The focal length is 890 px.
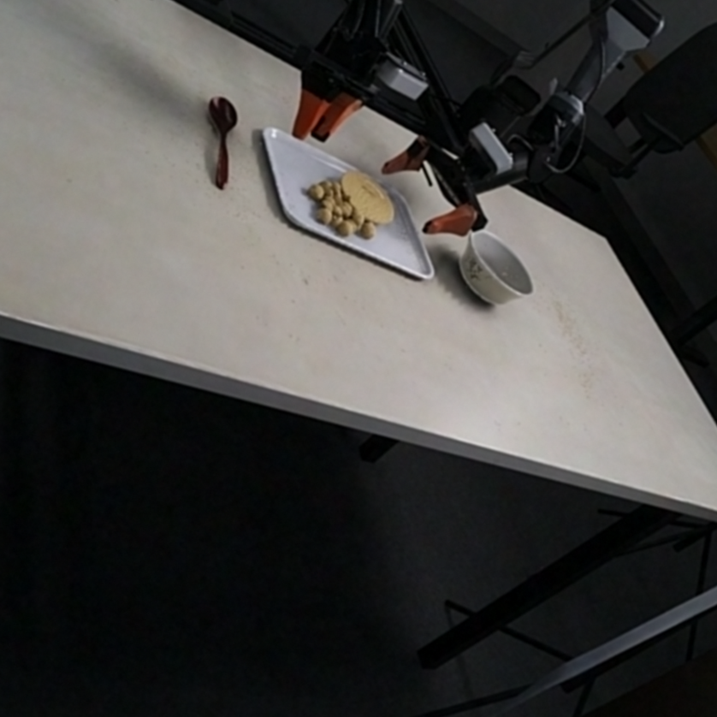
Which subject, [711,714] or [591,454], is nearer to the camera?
[591,454]

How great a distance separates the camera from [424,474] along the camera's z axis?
2292 mm

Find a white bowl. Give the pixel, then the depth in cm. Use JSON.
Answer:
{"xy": [487, 262], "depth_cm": 133.8}

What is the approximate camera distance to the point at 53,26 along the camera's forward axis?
1.007 meters

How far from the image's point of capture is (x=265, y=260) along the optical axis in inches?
38.92

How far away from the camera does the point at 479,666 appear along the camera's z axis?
6.468 ft

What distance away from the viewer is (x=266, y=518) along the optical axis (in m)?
1.831

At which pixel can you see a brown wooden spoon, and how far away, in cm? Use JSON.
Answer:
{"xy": [219, 118], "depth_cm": 111.9}

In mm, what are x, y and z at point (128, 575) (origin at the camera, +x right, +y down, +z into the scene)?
(-397, 375, 1533)

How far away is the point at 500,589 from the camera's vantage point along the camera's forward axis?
2.195 meters

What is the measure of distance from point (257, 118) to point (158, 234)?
1.213ft

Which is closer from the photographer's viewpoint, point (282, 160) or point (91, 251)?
point (91, 251)

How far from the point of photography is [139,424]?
176.5cm

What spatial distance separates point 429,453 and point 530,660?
570mm

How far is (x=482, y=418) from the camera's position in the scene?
3.546 feet

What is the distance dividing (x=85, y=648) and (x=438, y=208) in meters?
0.890

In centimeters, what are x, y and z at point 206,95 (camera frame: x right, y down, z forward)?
(-19.6, -34.0, 114.3)

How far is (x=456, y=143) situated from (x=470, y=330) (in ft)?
1.765
